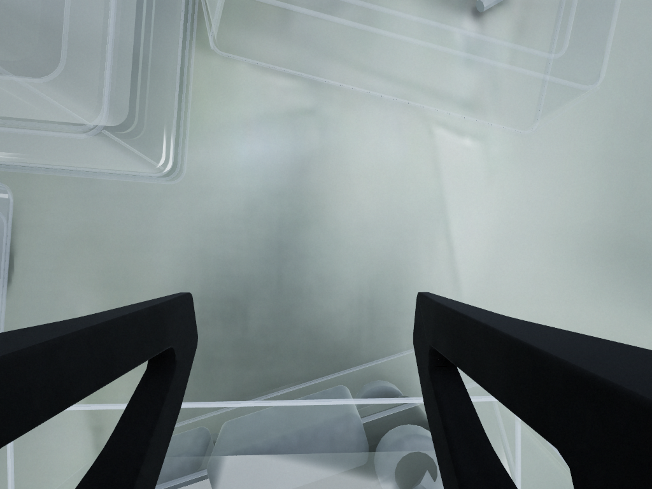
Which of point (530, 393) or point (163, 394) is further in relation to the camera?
point (163, 394)

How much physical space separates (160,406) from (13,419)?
3.9 cm

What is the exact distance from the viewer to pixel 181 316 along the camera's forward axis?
9.1 centimetres

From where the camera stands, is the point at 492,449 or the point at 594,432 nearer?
the point at 594,432

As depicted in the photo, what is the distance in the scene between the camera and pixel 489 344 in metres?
0.058

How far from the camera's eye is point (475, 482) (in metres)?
0.072

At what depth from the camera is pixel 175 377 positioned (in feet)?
0.288

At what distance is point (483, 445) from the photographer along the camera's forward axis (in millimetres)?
76

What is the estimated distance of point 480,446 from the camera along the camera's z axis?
7.6 cm

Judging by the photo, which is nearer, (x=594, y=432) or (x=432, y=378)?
(x=594, y=432)

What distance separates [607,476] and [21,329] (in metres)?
0.070

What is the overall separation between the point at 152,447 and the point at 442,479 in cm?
5.6

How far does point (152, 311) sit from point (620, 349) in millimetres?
72

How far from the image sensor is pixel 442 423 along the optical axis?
0.079 m

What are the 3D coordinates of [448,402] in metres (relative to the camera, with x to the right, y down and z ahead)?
(0.024, 0.031, 0.082)

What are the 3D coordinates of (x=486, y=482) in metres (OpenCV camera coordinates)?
(0.028, 0.041, 0.072)

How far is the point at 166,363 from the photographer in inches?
3.46
